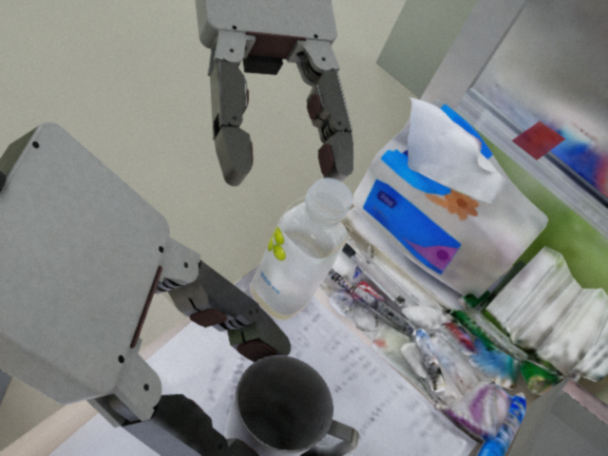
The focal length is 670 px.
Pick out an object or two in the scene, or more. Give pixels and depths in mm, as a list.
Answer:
- tissue box (411, 194): 771 mm
- clear water bottle (300, 242): 627 mm
- white tissues (568, 328): 742 mm

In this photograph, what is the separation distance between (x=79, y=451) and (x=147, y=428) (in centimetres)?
15.3

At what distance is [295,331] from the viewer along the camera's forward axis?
72.1 cm

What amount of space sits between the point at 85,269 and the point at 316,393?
243 mm

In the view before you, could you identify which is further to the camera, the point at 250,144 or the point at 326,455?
the point at 250,144

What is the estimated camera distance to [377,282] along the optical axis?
2.576 ft

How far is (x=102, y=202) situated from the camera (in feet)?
1.54

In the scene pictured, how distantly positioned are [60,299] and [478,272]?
1.663ft

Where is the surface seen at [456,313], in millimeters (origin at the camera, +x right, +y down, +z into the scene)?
(180, 101, 784)

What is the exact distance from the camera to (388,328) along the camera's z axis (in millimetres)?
759

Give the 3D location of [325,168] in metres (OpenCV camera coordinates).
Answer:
(0.023, -0.065, 0.726)

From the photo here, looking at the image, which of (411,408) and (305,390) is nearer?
(305,390)

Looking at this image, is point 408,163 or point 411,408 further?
point 408,163

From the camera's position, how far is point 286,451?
20.71 inches

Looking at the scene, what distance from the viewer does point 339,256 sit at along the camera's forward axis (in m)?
0.81

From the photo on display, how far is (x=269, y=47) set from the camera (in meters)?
0.75

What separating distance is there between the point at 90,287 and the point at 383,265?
0.44m

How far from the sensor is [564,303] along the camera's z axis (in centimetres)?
76.0
